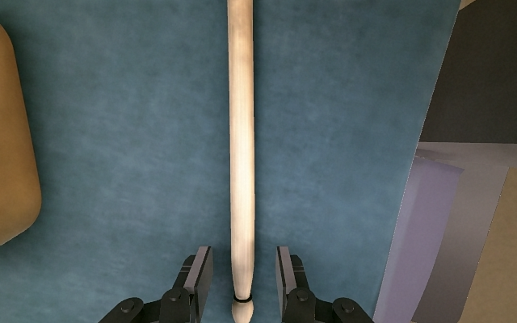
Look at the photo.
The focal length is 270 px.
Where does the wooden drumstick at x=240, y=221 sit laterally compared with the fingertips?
left 2 mm
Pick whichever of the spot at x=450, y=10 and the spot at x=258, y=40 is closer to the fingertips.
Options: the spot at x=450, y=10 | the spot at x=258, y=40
the spot at x=258, y=40
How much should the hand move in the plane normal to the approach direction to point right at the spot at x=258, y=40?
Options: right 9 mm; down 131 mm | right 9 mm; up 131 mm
right 9 mm; up 131 mm
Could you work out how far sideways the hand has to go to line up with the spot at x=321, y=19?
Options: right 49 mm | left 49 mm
right 49 mm
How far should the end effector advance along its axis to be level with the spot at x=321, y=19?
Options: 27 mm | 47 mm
47 mm
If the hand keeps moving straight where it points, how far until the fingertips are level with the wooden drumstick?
10 mm
